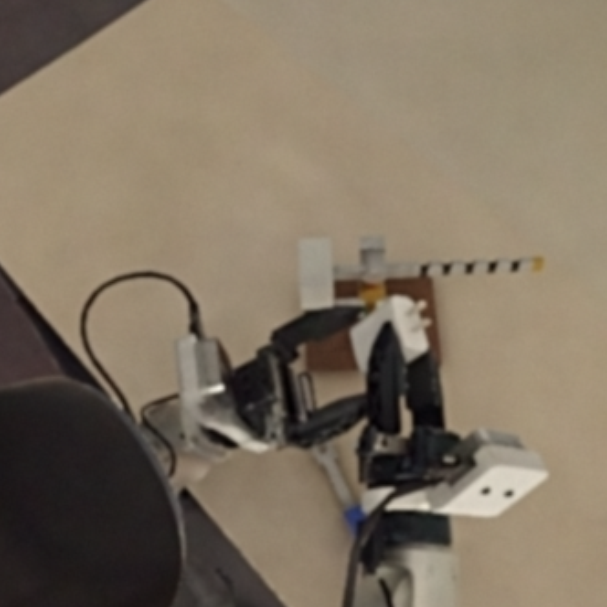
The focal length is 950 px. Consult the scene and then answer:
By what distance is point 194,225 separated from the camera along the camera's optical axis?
94.8cm

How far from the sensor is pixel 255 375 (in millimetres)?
685

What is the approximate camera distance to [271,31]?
106.9cm

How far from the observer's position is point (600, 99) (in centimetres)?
100.6

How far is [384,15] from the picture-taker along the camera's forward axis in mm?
1073

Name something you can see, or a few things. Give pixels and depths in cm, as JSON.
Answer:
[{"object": "white charger", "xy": [388, 311], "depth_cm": 64.7}]

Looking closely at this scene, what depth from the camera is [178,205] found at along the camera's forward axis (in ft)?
3.151

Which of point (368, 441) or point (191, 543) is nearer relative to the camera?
point (368, 441)

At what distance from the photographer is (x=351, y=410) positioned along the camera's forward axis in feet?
2.139

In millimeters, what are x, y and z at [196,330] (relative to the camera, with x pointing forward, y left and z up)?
(674, 76, -19)

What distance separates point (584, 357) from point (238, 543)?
344 millimetres

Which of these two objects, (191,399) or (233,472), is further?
(233,472)

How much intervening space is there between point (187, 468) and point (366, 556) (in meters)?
0.191

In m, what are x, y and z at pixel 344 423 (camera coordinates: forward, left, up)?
(0.657, -0.027, -0.081)

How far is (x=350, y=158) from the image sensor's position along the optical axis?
980mm

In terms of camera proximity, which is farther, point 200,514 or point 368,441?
point 200,514

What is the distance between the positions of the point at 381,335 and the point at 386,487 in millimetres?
101

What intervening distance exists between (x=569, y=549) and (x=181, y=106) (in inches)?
23.03
